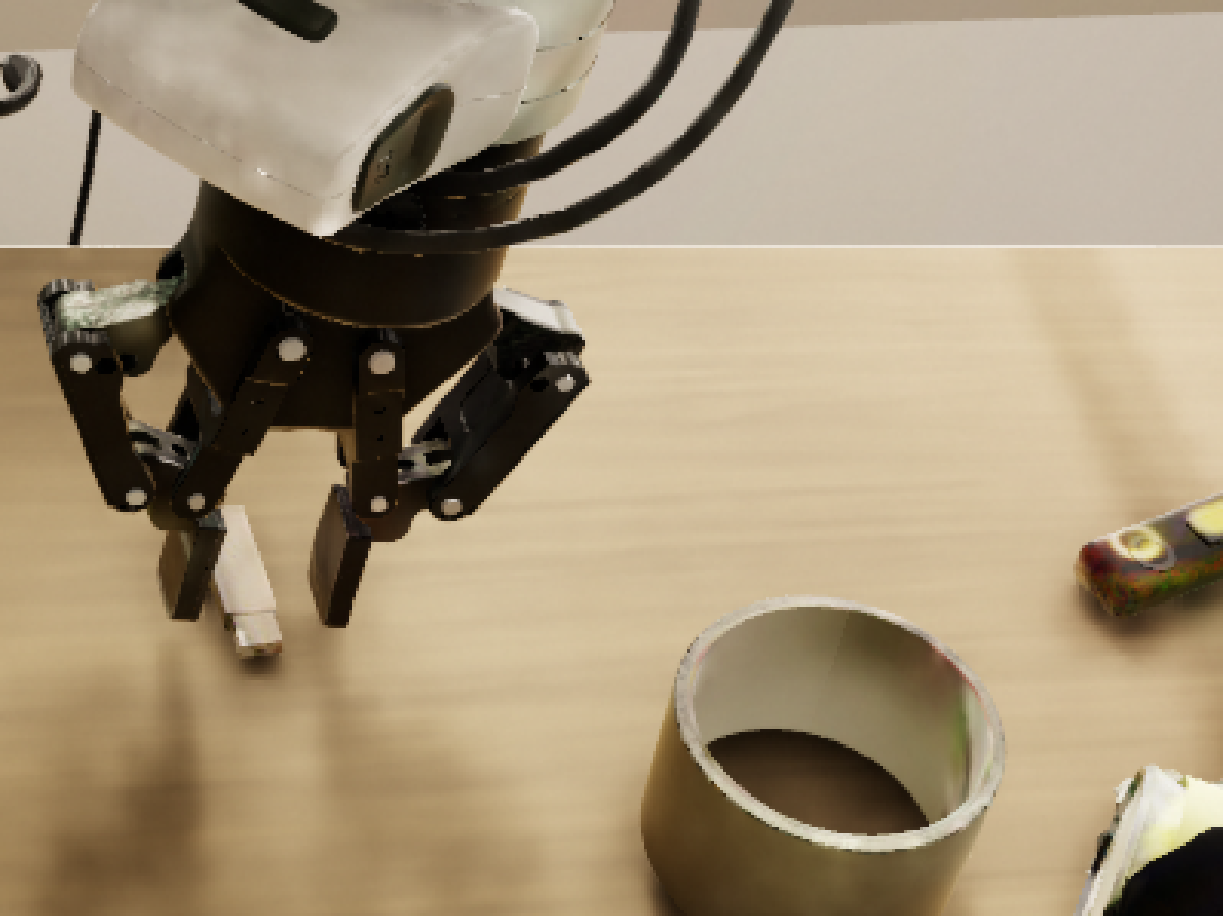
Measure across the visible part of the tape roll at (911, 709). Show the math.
Real size ~ 8.3 cm
Edges: (659, 729), (977, 835)
Apparent size = sqrt((977 - 659)**2 + (835 - 729)**2) = 335 px
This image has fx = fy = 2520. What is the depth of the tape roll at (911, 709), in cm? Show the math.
Depth = focal length * real size / apparent size = 2520 * 8.3 / 335 = 62.4 cm
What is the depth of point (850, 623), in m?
0.666
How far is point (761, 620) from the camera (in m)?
0.659
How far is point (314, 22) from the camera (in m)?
0.498
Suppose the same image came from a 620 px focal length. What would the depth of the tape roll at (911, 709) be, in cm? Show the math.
Depth = focal length * real size / apparent size = 620 * 8.3 / 335 = 15.4 cm
